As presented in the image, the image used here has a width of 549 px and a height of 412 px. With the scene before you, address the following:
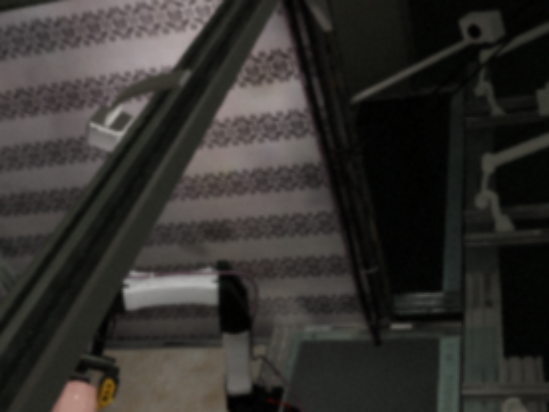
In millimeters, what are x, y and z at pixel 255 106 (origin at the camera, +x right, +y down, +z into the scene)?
(-38, -206, 1420)

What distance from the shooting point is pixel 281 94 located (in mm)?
1389

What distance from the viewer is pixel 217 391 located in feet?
5.541

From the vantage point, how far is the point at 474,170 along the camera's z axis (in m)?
2.164

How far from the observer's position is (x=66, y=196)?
5.578 feet

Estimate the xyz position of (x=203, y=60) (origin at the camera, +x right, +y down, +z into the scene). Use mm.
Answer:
(-76, -157, 747)

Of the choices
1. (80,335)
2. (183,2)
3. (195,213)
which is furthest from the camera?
(195,213)

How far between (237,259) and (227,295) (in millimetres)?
421

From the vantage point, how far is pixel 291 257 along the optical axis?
1.663 meters

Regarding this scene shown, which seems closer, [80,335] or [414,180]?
[80,335]

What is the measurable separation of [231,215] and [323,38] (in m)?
0.523

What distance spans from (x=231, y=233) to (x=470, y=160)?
978 millimetres

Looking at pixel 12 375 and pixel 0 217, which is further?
pixel 0 217

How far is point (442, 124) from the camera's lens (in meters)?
2.445

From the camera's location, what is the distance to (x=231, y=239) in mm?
1671

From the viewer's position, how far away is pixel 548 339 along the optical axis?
2.490 meters

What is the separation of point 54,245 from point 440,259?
1.497 m
